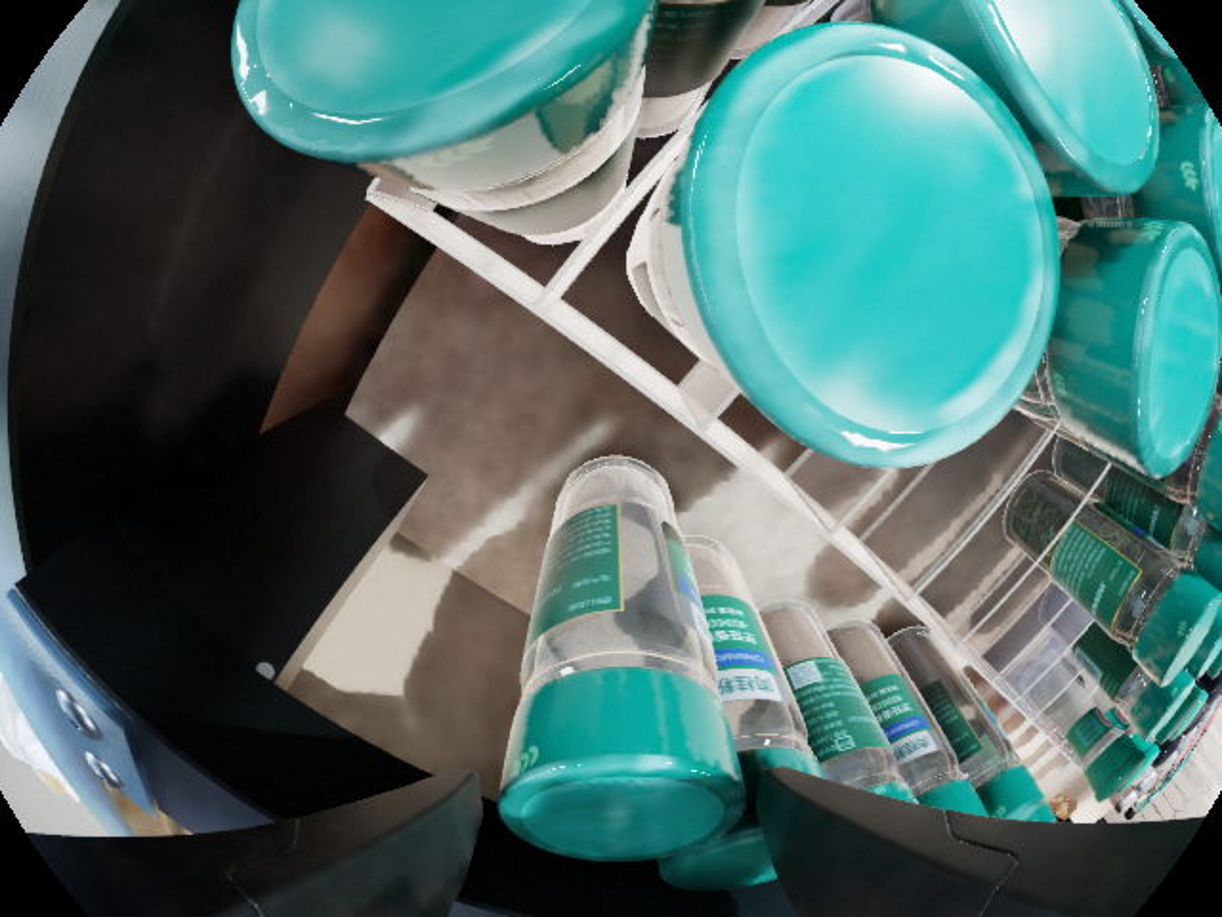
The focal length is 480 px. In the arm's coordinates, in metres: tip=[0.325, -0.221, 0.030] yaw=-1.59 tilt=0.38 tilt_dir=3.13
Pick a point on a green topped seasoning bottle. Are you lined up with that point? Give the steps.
Green topped seasoning bottle: at (1087, 717)
Where the gripper would land: (616, 626)
Offset right in the picture: about 0.301 m
Offset up in the picture: about -0.134 m
Picture right, in the arm's axes = (cos(yaw), sin(yaw)) = (cos(-1.59), sin(-1.59)) = (-0.019, -1.000)
Picture up, in the arm's axes = (-sin(yaw), cos(yaw)) = (1.000, -0.019)
Move = offset right * picture right + offset up * picture up = 0.301 * (-0.019, -1.000) + (-0.134) * (1.000, -0.019) = (-0.140, -0.298) m
New position = tip + move = (0.325, -0.221) + (-0.140, -0.298) = (0.185, -0.519) m
Length of the move = sqrt((-0.140)^2 + (-0.298)^2) = 0.329 m
Lined up (within 0.02 m)? 0.329 >= 0.02, so no
